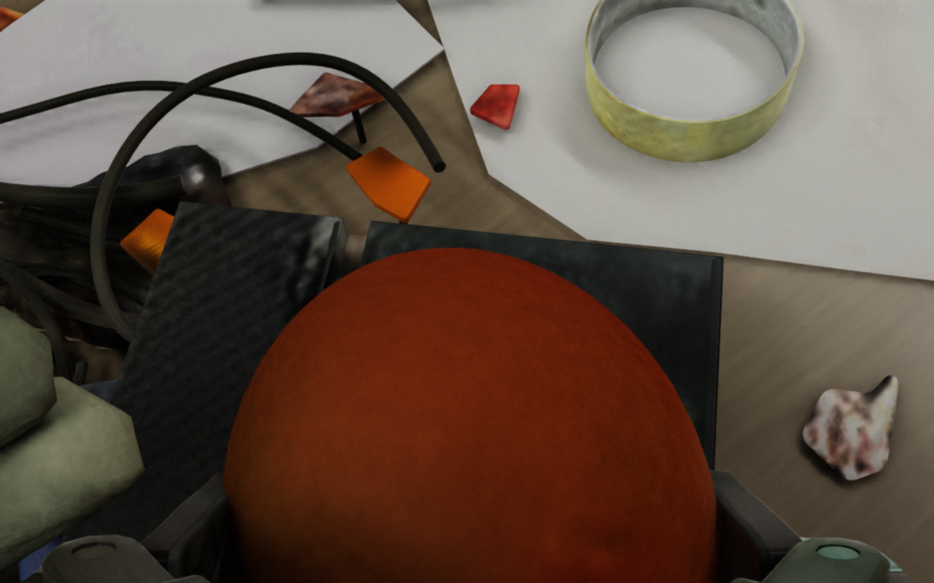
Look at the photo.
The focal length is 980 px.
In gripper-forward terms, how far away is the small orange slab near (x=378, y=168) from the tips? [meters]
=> 0.16
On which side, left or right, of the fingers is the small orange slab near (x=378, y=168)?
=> left
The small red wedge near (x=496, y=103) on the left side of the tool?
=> No
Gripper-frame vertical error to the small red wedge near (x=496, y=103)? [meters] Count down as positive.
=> -0.09
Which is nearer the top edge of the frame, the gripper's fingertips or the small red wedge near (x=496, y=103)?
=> The small red wedge near (x=496, y=103)
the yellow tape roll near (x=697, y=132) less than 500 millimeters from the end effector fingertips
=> Yes
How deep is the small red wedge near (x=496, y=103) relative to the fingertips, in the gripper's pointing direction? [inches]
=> 9
